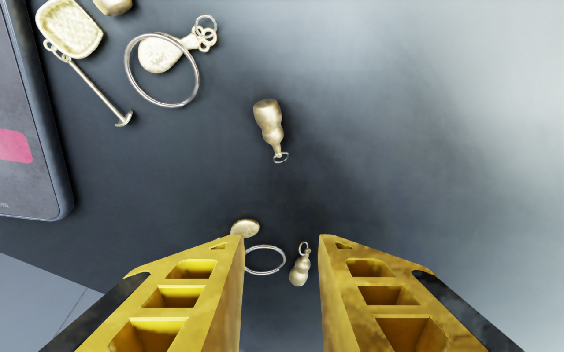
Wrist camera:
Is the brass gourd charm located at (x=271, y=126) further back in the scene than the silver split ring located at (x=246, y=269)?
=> No.
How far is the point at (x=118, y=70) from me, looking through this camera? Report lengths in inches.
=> 4.0 in.
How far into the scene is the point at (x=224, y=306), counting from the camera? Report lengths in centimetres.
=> 6.0 cm.
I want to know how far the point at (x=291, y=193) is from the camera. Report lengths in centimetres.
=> 13.7 cm.
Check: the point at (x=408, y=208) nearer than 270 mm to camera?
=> Yes.
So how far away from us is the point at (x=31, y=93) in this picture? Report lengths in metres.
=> 0.095 m.
